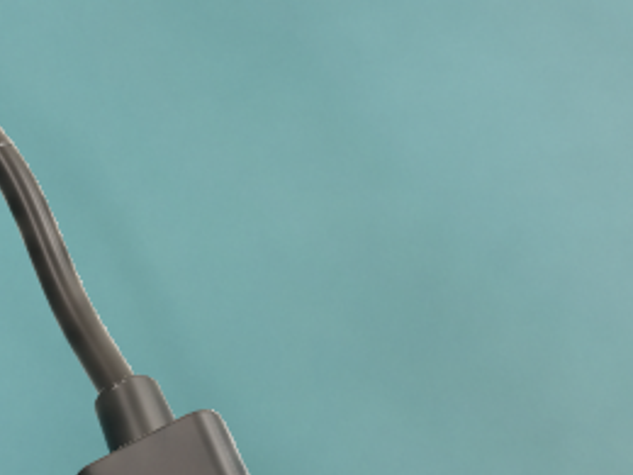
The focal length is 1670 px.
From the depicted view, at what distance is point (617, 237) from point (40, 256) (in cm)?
9.1

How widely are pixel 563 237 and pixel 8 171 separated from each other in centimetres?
8.5

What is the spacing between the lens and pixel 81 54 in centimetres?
25.6

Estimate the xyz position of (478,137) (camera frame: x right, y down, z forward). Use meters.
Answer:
(0.023, -0.014, 0.238)

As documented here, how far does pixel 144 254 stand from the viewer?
0.223 meters

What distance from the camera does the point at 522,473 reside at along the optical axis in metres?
0.193

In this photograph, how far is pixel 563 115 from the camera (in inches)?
9.46

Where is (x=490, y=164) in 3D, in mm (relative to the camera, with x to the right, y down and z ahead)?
(24, -10, 233)

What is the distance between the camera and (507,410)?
201 millimetres

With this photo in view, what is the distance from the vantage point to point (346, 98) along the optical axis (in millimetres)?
245

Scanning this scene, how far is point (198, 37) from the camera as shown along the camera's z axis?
258 millimetres

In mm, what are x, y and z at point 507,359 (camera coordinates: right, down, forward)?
(24, 15, 207)

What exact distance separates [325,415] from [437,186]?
44 millimetres

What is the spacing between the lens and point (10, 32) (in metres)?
0.261

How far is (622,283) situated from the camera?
215 mm
